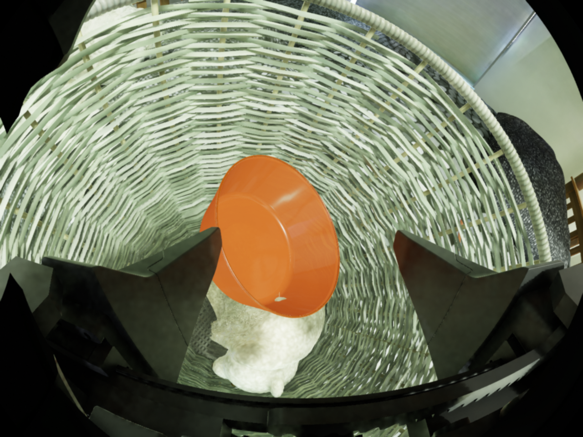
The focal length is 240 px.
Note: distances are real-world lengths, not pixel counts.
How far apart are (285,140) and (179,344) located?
150 mm

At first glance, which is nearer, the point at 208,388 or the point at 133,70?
the point at 133,70

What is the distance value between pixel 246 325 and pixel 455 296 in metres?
0.16

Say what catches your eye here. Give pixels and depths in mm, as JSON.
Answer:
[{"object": "wicker basket", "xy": [164, 220], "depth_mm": 196}]

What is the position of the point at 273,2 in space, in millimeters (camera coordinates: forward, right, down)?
(696, -77, -899)

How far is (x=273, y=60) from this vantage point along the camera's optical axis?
11.1cm

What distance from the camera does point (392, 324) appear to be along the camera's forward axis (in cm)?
16.8

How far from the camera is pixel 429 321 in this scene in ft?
0.26

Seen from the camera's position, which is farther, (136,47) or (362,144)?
(362,144)

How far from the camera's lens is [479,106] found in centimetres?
9.2

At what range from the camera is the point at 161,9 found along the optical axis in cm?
6.5

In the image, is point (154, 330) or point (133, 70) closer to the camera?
point (154, 330)

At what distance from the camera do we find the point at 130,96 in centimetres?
9.1

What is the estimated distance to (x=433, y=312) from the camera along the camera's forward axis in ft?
0.25

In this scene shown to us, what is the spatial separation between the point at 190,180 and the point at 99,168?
0.08m

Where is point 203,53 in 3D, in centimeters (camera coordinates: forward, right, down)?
(9.6, -4.5, -8.4)

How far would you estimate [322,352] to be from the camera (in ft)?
0.72

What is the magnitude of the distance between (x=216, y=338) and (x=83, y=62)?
1.886 ft
